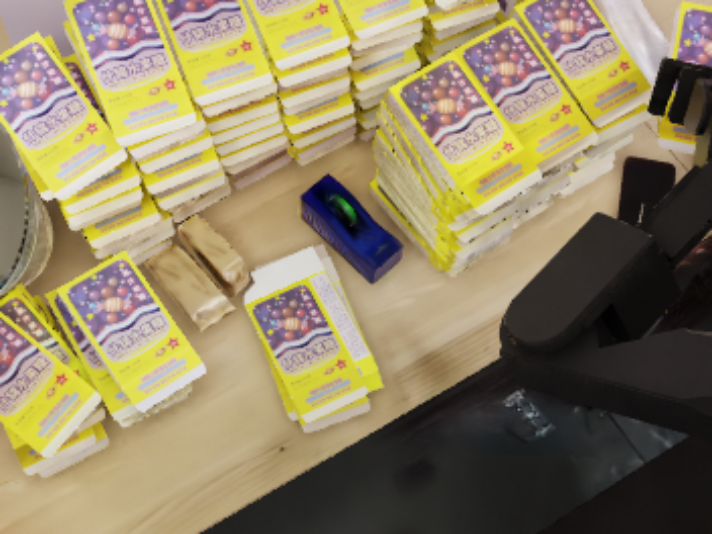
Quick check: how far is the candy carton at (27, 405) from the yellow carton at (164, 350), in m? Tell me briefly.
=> It comes to 0.17 m.
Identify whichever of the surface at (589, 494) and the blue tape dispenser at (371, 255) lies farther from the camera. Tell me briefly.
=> The surface at (589, 494).
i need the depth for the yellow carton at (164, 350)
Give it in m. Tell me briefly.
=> I'd estimate 1.34 m.
